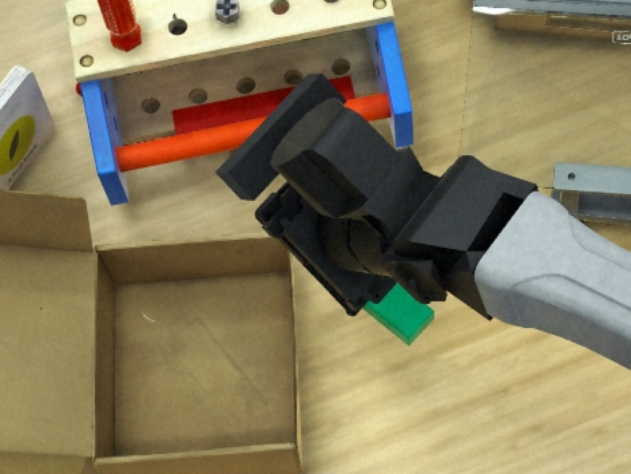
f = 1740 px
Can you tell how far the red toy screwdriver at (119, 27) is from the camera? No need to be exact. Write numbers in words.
One hundred thirty centimetres
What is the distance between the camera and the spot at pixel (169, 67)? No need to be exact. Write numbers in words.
One hundred forty-six centimetres
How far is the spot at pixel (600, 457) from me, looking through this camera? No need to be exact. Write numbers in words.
One hundred thirty centimetres
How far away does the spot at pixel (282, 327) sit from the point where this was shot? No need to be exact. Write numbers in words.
One hundred thirty-six centimetres
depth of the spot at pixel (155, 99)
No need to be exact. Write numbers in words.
One hundred forty-five centimetres
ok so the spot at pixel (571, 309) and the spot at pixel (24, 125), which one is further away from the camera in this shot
The spot at pixel (24, 125)
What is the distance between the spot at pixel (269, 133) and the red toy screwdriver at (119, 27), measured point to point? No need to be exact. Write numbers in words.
Twenty-five centimetres
